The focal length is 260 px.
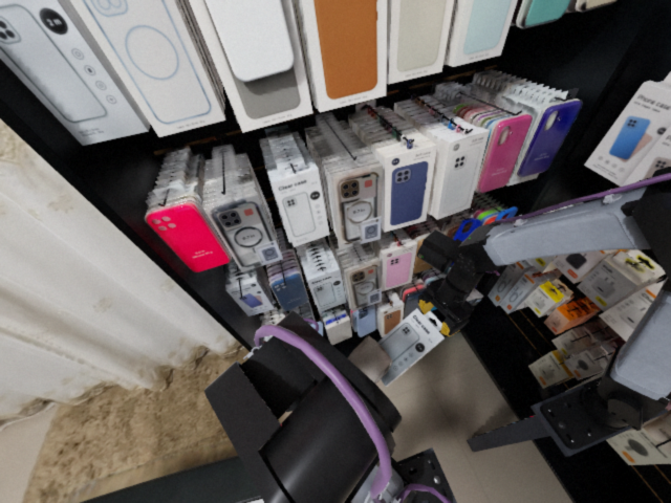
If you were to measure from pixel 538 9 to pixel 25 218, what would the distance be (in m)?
1.153

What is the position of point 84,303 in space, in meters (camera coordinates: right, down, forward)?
(-0.808, 0.167, 0.841)

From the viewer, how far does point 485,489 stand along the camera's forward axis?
38.54 inches

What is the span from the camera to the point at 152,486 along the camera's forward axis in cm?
57.1

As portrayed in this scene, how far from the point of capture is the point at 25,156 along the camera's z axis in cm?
53.5

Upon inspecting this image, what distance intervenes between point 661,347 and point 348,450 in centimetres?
42.4

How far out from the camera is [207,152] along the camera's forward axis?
61.2 cm

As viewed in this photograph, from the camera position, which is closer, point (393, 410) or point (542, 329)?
point (393, 410)

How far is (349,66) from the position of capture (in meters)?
0.350

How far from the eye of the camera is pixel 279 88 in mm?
342

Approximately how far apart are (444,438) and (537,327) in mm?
644

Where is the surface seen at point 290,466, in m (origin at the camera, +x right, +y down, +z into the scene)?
(-0.027, 0.128, 0.156)

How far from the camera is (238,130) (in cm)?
60.8

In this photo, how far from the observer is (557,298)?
2.541 ft

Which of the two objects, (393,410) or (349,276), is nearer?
(393,410)

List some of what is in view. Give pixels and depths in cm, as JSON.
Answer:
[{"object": "light blue case box", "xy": [468, 40], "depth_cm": 37.8}, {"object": "white phone case box", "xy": [121, 27], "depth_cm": 26.0}, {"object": "clear ring case", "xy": [347, 186], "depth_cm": 48.9}, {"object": "curtain", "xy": [132, 350], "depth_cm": 113.3}]

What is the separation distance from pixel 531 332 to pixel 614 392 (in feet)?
3.252

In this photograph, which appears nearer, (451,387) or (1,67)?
(1,67)
